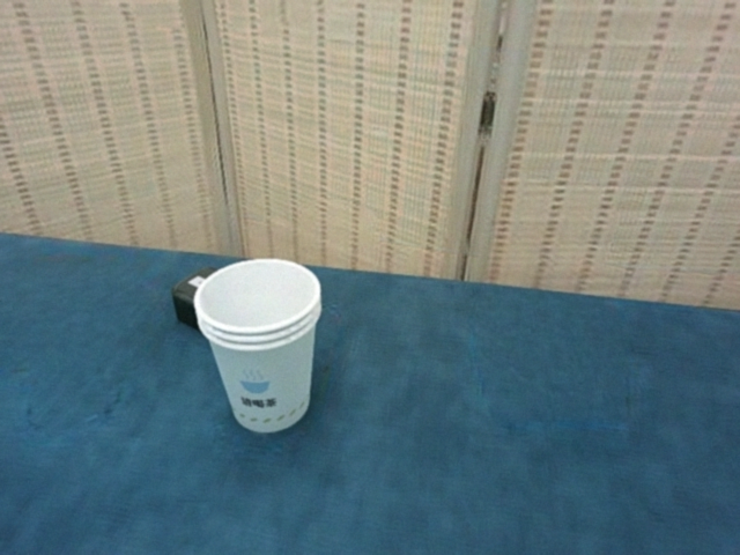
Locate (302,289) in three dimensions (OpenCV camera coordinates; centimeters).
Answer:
(-4.3, 0.8, 31.4)

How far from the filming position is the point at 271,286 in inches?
12.71

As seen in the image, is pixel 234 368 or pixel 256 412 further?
pixel 256 412

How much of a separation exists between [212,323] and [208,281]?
0.138 ft

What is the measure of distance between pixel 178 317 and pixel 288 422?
0.147 metres

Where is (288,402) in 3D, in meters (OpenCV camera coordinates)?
(-0.051, 0.078, 0.306)

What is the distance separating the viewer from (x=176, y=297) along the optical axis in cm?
38.9

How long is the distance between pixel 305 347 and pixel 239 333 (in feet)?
0.146

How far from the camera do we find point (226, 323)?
316 millimetres

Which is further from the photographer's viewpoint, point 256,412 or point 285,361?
point 256,412

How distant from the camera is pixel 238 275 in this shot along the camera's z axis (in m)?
0.312

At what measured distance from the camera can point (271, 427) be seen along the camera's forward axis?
0.314 metres

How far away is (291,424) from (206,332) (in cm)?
9.2

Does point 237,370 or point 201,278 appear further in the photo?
point 201,278

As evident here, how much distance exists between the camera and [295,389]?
30.3 cm

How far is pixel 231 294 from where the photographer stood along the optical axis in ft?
1.030

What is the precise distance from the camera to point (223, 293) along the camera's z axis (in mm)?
308

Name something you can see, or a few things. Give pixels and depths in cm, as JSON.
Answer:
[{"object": "white paper cup", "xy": [290, 296], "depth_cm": 32.3}]
